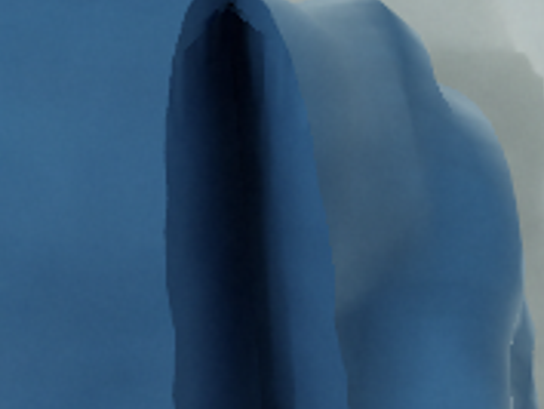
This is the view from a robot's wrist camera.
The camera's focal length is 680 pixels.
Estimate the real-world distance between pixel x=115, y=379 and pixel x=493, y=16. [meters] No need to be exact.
0.06 m
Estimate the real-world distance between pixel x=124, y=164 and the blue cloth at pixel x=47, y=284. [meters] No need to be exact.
0.01 m
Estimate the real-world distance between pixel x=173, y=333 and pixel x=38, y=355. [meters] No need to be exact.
0.01 m
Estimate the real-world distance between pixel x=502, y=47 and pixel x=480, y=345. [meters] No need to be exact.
0.04 m
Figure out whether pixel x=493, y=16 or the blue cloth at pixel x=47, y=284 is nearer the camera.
the blue cloth at pixel x=47, y=284
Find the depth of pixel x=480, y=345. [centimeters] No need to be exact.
5 cm
